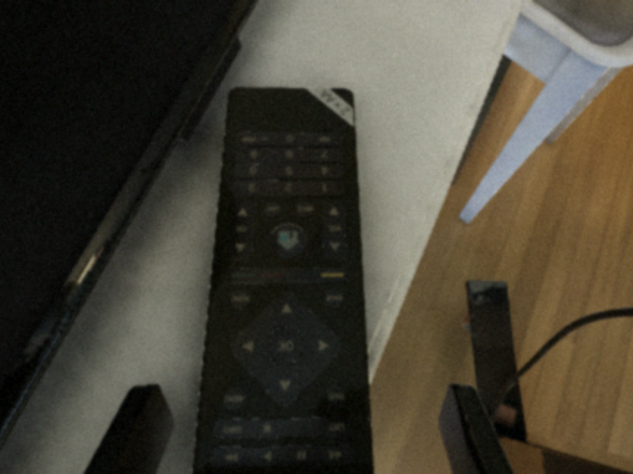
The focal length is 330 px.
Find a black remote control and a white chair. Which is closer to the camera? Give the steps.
Black remote control: pixel (311, 317), depth ≈ 11.1 cm
White chair: pixel (583, 77), depth ≈ 45.7 cm
Comparison: 11.1 < 45.7
Closer: black remote control
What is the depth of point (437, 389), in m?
0.722
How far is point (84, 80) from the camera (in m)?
0.098
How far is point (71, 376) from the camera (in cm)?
12.7
